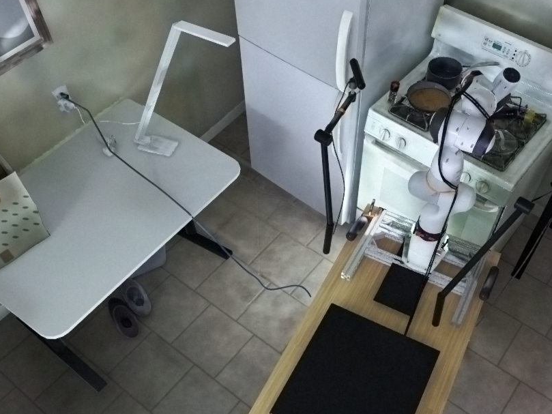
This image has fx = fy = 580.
> does the desk lamp located at column 153, row 146 sit further than 1 metre away from the lens
yes
> In this picture, how far from the camera is the dark grey saucepan located at column 450, row 77 in meters?
I'd say 2.80 metres.
> From the camera's point of view, which is nearer: the spot at pixel column 9, row 48 or the spot at pixel column 205, row 310?
The spot at pixel column 9, row 48.
> Judging from the image, how far is the spot at pixel column 498, row 367 from the spot at pixel column 181, row 406 in meters?
Around 1.59 metres, point to point.
> Of the spot at pixel column 475, row 144 and the spot at pixel column 425, row 215, which lies nearer to the camera?
the spot at pixel column 475, row 144
> Given 1.5 metres, is the shoe located at column 136, row 301 nearer the camera than that?
no
